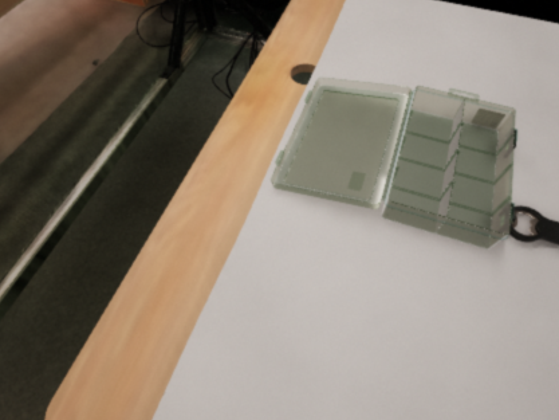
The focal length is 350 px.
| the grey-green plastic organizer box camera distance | 431 millimetres |
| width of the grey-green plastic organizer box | 278 millimetres |
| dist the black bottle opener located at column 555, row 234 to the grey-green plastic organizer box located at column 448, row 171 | 135 millimetres |
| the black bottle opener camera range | 395 millimetres |
